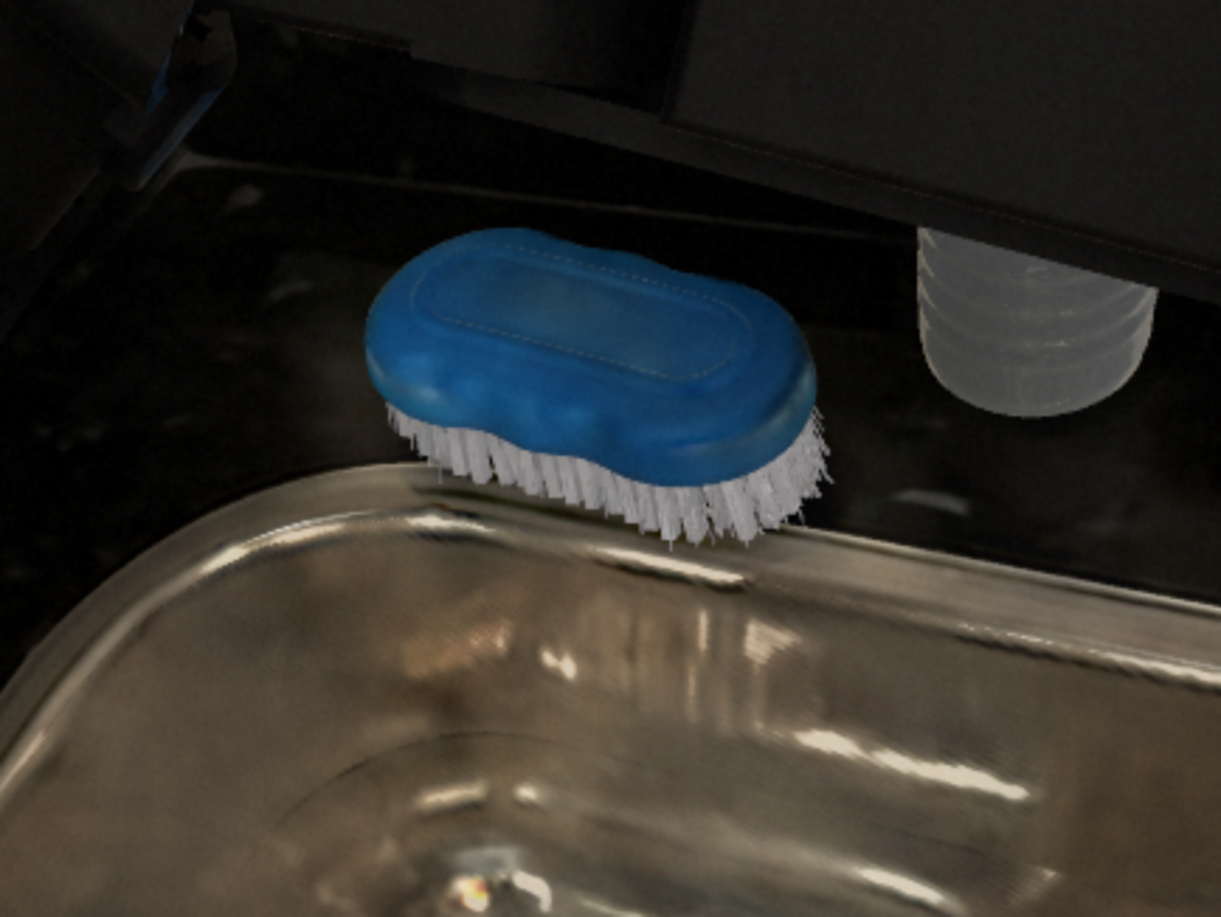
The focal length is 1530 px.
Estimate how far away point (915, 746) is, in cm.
42.8
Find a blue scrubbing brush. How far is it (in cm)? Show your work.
Pixel: (561, 392)
Opposite edges: (368, 314), (826, 453)
Size in pixels = √((826 − 368)² + (453 − 314)²) = 479 px
Actual size ≈ 13.1 cm
Distance = focal length × actual size ÷ size in pixels = 1530 × 13.1 ÷ 479 = 41.8 cm
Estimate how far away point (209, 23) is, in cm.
25.6
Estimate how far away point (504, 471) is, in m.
0.421
